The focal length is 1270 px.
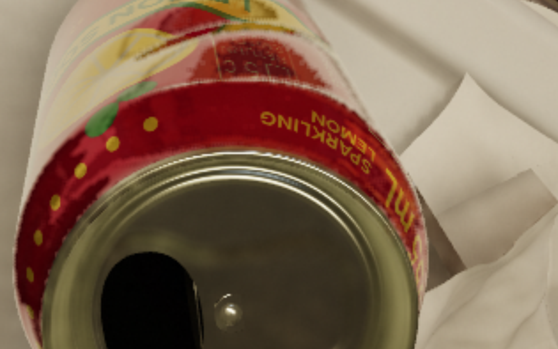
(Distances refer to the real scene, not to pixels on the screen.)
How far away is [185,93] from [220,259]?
0.98 inches

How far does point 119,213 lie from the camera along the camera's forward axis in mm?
182

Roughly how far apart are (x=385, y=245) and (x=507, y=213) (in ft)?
0.38

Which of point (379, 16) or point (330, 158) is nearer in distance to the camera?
point (330, 158)

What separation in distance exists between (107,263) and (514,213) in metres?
0.14

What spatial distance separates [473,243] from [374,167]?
10.4cm

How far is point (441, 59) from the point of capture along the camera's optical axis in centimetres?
29.8

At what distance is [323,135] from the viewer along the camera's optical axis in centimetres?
18.6

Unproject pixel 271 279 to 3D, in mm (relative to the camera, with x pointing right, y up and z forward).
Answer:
(-1, -15, 188)

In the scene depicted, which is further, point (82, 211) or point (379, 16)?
point (379, 16)

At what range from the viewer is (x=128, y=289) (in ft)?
0.81

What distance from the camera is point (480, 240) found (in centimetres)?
28.8

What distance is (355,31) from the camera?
0.978 feet

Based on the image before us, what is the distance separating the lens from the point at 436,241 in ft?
0.93

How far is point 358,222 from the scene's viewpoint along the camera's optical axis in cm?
18.7

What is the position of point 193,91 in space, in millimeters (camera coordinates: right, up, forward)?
(-12, 12, 187)
